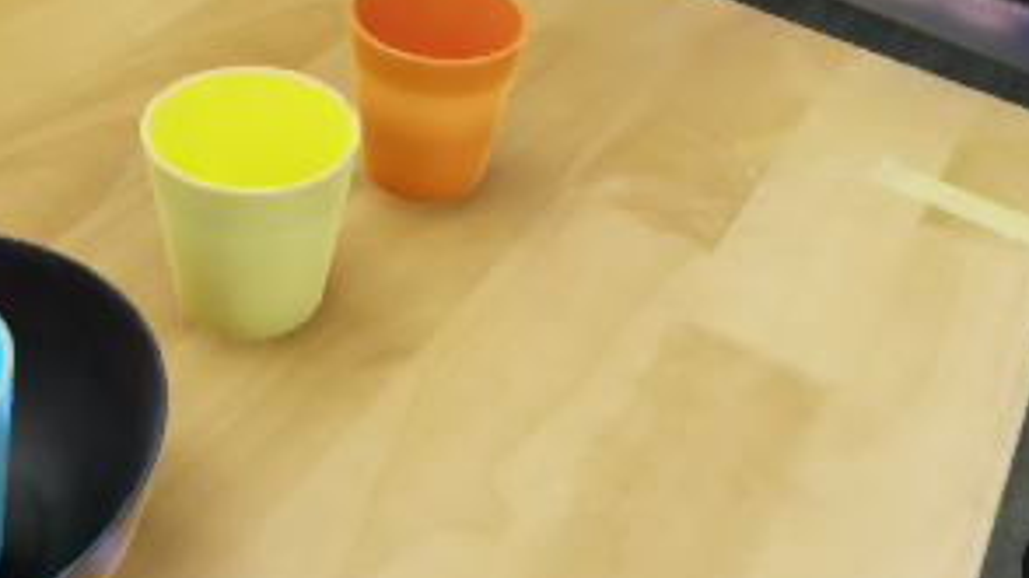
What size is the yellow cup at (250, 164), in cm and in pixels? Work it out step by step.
True size ≈ 10.4 cm
Opposite edges: (250, 67), (250, 339)
Size in the image = 339 − 67 = 272 px
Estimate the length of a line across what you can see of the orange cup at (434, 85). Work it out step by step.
True size ≈ 6.6 cm
Opposite edges: (354, 85), (510, 85)
Size in the image = 510 − 354 = 156 px
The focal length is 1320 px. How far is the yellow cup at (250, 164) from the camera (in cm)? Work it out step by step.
Depth = focal length × true size ÷ size in the image = 1320 × 10.4 ÷ 272 = 50.5 cm
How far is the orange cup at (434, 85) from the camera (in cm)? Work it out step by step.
Depth = focal length × true size ÷ size in the image = 1320 × 6.6 ÷ 156 = 55.8 cm
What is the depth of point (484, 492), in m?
0.47
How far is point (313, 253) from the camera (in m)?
0.49
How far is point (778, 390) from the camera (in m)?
0.53
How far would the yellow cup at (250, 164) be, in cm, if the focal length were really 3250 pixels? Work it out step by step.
Depth = focal length × true size ÷ size in the image = 3250 × 10.4 ÷ 272 = 124.3 cm
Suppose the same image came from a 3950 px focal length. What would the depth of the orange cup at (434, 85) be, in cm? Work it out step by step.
Depth = focal length × true size ÷ size in the image = 3950 × 6.6 ÷ 156 = 167.1 cm
